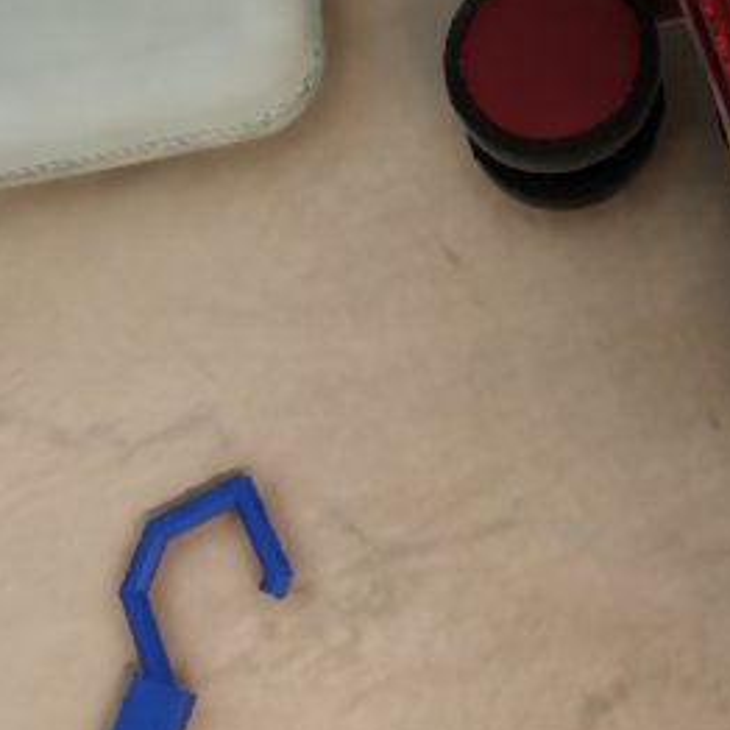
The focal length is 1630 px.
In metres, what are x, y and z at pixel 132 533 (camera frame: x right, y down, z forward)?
(-0.066, 0.048, 0.461)

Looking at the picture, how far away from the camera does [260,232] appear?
0.481 meters

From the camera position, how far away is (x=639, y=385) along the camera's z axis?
1.442 feet

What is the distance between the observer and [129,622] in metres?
0.445

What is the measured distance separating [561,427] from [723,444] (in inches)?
1.70

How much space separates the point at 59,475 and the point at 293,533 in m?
0.074

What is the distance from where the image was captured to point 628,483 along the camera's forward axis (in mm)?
432

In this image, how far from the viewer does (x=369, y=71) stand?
489 mm

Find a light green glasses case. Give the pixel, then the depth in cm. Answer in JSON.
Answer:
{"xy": [157, 59], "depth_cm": 45.2}

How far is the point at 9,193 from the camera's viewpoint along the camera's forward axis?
505mm

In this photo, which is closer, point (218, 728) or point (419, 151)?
point (218, 728)

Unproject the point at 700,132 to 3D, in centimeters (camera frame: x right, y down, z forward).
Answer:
(9.4, -6.5, 45.8)

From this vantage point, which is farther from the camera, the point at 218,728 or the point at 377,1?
the point at 377,1

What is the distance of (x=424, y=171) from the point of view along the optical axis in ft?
1.557

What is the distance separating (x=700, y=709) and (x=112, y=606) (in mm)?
164

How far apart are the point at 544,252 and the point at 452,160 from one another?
4.0cm

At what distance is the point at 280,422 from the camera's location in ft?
1.512
